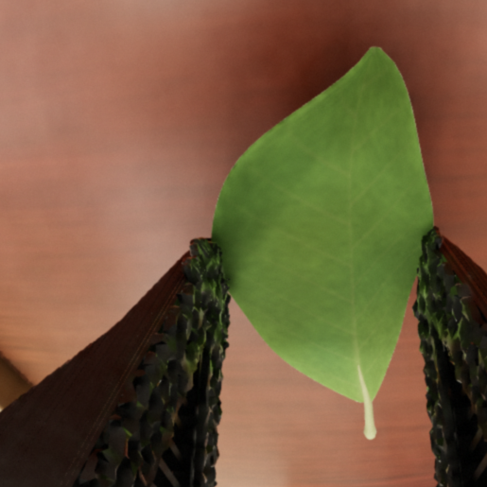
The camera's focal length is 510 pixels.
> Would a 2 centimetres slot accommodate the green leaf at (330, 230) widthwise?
nope
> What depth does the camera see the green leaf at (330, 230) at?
9.6 centimetres
